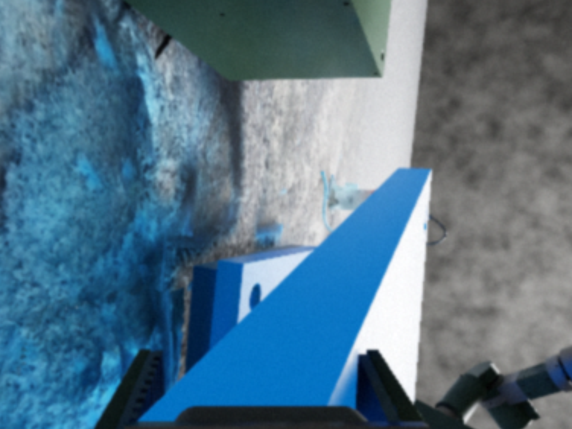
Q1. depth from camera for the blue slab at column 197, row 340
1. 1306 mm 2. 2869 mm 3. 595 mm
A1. 3

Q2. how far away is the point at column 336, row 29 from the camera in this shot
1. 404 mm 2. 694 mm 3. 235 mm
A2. 1

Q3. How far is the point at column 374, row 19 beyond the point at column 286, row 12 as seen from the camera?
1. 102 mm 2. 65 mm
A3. 2

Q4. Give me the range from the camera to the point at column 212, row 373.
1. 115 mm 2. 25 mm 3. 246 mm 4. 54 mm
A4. 1

